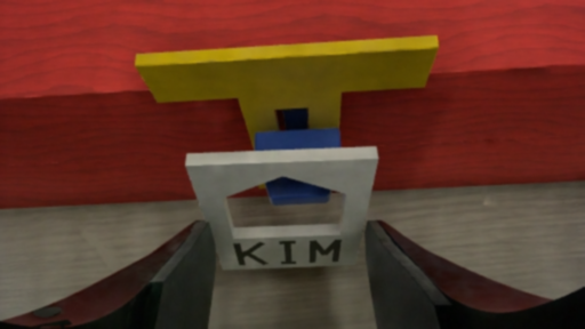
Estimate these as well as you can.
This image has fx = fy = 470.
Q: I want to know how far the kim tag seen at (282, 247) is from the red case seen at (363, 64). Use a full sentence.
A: A string stretched from the kim tag seen at (282, 247) to the red case seen at (363, 64) would measure 69 millimetres.
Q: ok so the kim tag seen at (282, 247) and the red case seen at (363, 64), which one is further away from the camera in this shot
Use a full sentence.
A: Between the kim tag seen at (282, 247) and the red case seen at (363, 64), the more distant from the lens is the kim tag.
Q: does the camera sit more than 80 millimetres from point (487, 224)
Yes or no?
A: yes
